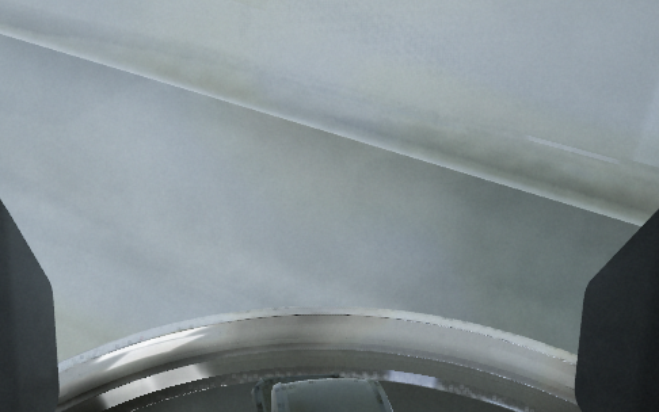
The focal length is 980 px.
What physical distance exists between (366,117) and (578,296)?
0.303 ft

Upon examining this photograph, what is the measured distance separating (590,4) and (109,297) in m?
0.242

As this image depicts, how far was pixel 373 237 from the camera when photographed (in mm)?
324

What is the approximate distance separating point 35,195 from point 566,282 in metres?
0.229

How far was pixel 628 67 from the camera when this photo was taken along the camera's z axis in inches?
8.33

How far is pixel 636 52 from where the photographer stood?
0.210 meters

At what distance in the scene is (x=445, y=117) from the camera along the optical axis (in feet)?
0.767

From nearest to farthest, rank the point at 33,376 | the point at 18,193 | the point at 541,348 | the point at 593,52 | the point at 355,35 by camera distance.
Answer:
1. the point at 33,376
2. the point at 541,348
3. the point at 593,52
4. the point at 355,35
5. the point at 18,193

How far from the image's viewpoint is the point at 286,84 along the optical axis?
254mm

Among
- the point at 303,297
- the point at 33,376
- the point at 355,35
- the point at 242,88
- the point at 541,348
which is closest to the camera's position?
the point at 33,376

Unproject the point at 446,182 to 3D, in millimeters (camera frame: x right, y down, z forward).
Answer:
(35, -7, 297)

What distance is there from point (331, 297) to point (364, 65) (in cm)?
12.6

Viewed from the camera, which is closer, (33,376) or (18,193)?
(33,376)

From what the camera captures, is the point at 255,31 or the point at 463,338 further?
the point at 255,31

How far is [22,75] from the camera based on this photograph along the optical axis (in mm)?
380

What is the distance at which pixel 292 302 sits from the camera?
357mm

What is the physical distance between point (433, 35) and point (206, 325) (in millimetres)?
89

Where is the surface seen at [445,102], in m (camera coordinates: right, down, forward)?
(0.027, -0.024, 0.233)

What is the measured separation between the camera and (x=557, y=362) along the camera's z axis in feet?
0.613

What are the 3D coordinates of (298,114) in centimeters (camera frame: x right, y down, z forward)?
(-0.8, -2.4, 25.9)

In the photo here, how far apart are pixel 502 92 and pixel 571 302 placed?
0.306 feet

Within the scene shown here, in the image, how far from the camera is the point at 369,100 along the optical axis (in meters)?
0.243
